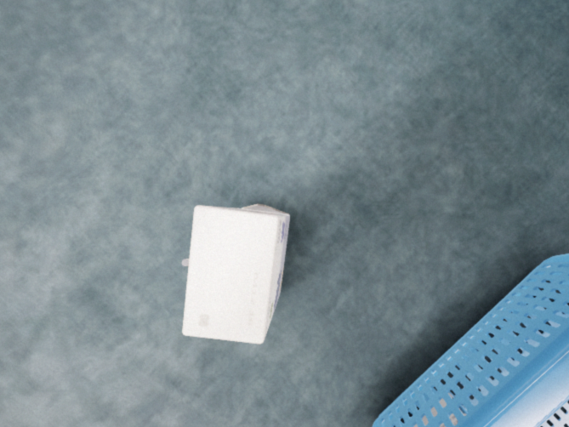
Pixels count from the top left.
The 3D distance between the point at (505, 397) and the point at (229, 233) comes to 138 millimetres.
Straight-line distance, the blue basket at (544, 372) to the point at (460, 396): 59 millimetres.
Given the point at (401, 401) and the point at (460, 396), the farther one from the lens is the point at (401, 401).
In camera coordinates, the blue basket at (544, 372) has a depth of 96 millimetres.
From the lens, the point at (213, 249) is about 131 millimetres away.
